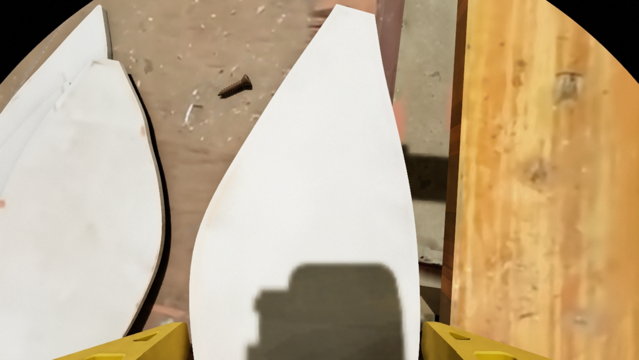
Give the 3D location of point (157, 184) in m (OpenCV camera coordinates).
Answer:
(-0.087, 0.002, 0.120)

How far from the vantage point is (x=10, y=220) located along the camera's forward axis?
11.7 cm

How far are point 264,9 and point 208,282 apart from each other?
14.7cm

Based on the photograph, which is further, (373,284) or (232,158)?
(232,158)

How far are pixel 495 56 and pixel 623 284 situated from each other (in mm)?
112

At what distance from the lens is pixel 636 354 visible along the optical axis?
0.093 metres

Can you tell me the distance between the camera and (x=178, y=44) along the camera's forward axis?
0.440 feet

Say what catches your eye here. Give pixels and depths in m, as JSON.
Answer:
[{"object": "white leaf-shaped cutout", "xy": [302, 270], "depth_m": 0.086}, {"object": "screw", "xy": [231, 88], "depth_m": 0.125}]

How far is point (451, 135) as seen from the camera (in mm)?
113

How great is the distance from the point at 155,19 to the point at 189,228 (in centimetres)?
13.0

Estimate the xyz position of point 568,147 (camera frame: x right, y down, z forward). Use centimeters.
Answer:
(11.1, -1.5, 9.9)

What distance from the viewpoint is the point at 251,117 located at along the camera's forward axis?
12.6 cm

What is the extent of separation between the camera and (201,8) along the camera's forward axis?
13.5cm

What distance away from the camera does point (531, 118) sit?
10.1cm

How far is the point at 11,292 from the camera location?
0.113m

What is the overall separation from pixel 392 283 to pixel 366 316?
16 mm

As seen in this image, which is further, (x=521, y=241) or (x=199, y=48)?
(x=199, y=48)
